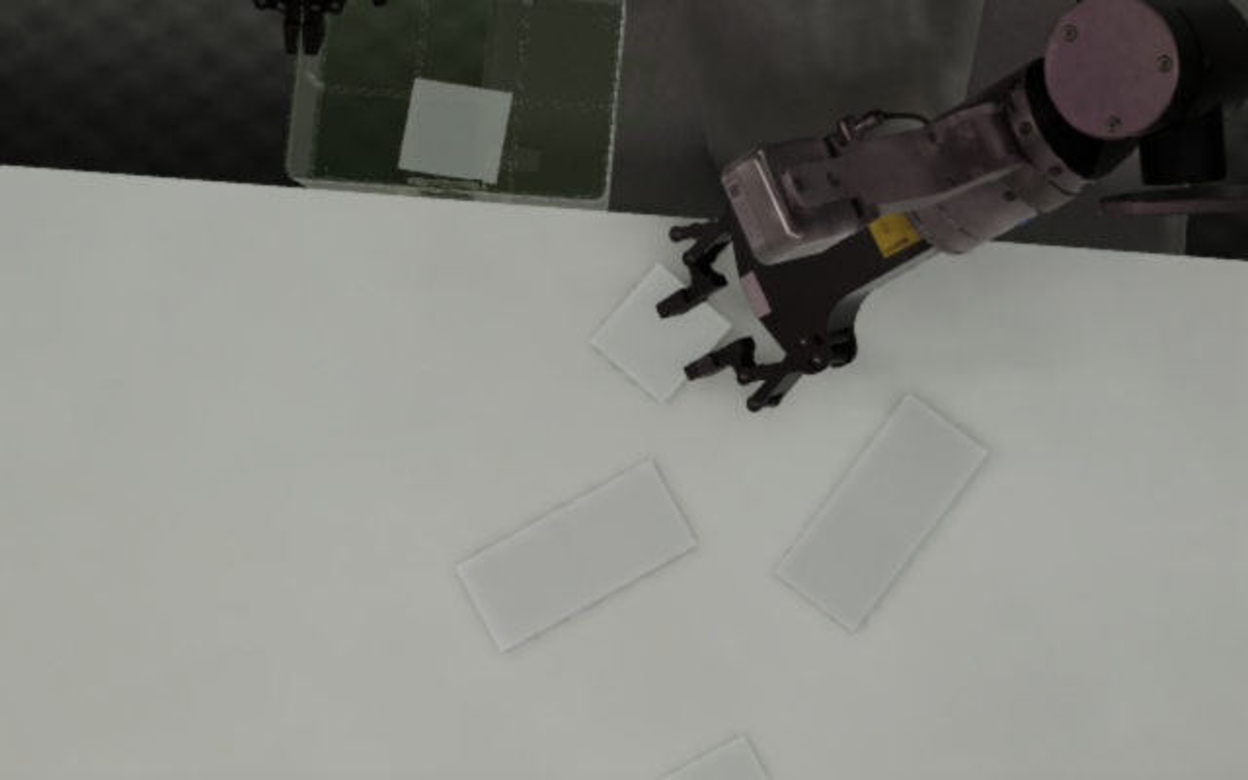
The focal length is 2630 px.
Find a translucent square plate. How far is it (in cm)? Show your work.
Location: (449, 129)
Endpoints: (405, 122), (505, 139)
Size in the image = sqrt((505 - 405)^2 + (139 - 122)^2) = 101 px
True size: about 5.2 cm
Distance = focal length * true size / size in the image = 2630 * 5.2 / 101 = 135.4 cm
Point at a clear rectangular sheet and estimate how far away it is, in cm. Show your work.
Location: (923, 455)
Endpoints: (812, 604), (949, 421)
Size in the image = sqrt((949 - 812)^2 + (604 - 421)^2) = 229 px
True size: about 10.7 cm
Distance = focal length * true size / size in the image = 2630 * 10.7 / 229 = 122.9 cm
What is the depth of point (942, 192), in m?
1.057
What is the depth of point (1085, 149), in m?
1.070
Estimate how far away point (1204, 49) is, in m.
1.037
